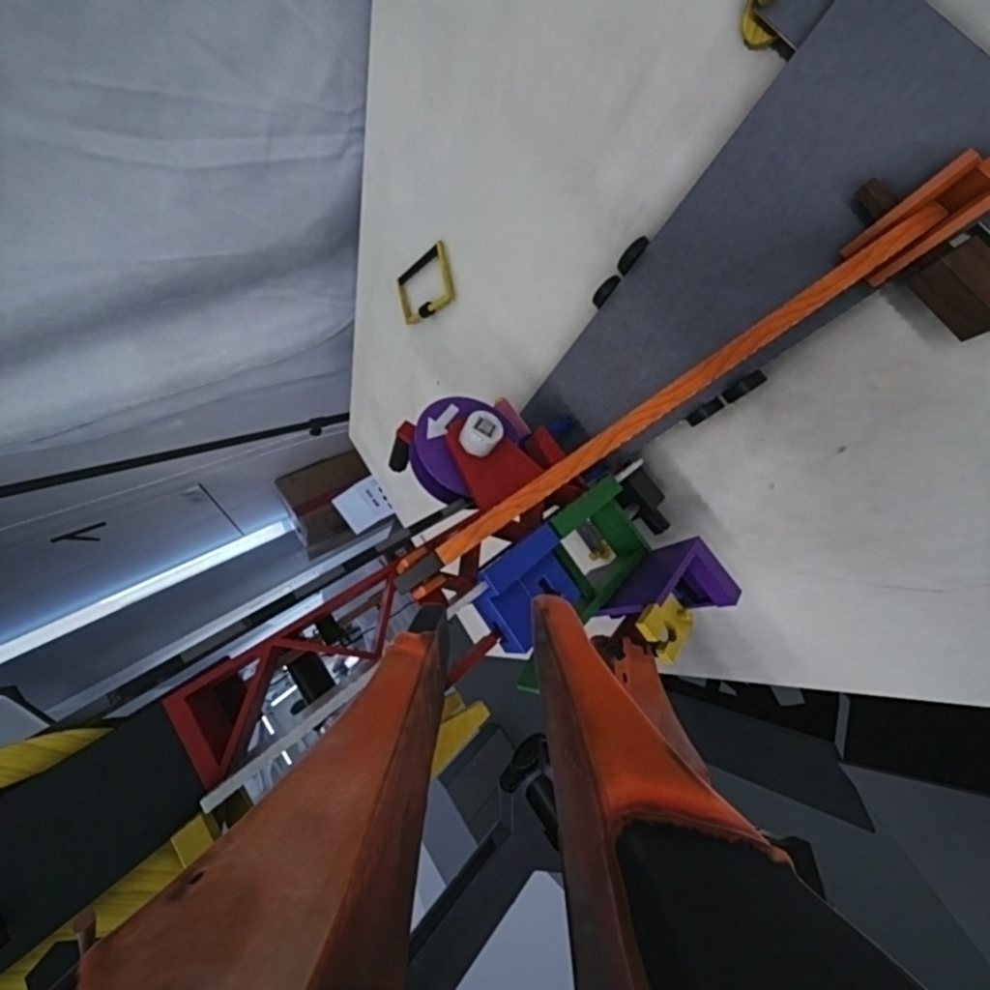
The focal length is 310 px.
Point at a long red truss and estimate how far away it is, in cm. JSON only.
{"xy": [171, 771], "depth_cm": 9.5}
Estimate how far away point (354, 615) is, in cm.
15.9
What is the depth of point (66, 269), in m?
0.35
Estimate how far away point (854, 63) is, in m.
0.12
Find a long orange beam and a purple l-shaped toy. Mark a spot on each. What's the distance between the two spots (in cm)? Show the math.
Long orange beam: at (587, 452), depth ≈ 12.5 cm
Purple l-shaped toy: at (631, 593), depth ≈ 17.9 cm
Gap across the image ≈ 8.4 cm
Depth gap = 17.9 − 12.5 = 5.4 cm
Straight-line distance = √(gap across the image² + depth gap²) = √(8.4² + 5.4²) = 10.0 cm
